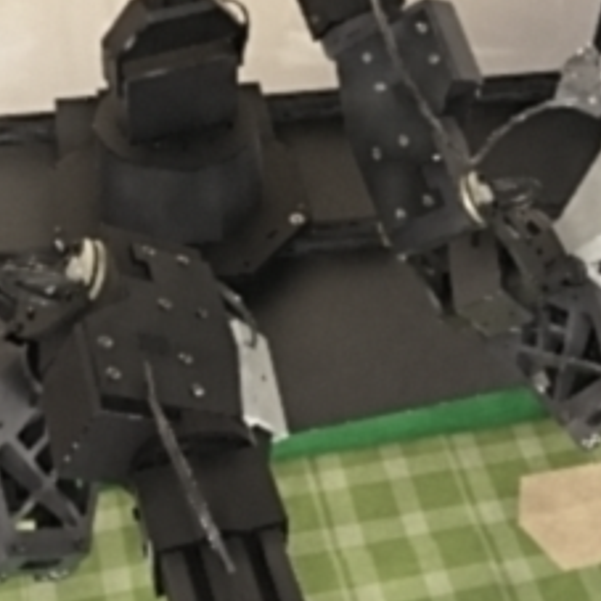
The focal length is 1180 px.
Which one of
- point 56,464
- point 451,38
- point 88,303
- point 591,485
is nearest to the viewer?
point 56,464

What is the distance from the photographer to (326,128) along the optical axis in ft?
3.525

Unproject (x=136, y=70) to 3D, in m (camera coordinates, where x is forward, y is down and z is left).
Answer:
(0.848, -0.165, 0.117)

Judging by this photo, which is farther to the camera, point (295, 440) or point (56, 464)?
point (295, 440)

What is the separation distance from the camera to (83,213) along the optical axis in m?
0.936

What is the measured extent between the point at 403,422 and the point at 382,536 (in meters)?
0.089

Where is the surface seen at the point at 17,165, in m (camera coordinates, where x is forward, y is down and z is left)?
(1.021, -0.115, 0.241)

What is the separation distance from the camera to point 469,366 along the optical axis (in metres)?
0.882

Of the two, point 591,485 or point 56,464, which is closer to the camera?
point 56,464

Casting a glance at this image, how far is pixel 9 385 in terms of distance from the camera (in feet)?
1.753

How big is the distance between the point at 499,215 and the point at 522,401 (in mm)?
212

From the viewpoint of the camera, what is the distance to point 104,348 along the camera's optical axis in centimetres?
41.1

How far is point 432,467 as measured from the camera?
0.718m

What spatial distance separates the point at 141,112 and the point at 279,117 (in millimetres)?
232

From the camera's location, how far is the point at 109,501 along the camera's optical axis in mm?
693

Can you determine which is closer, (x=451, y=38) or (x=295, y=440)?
(x=451, y=38)

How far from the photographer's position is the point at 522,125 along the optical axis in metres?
1.090

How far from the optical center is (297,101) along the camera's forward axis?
106.8 centimetres

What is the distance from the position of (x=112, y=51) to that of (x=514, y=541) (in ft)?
1.413

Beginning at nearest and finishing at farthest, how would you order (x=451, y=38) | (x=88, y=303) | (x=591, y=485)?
(x=88, y=303), (x=451, y=38), (x=591, y=485)

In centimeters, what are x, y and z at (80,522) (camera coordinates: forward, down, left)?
(54.4, 10.1, 10.0)

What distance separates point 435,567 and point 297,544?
0.080 meters

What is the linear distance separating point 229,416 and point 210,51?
0.506 m
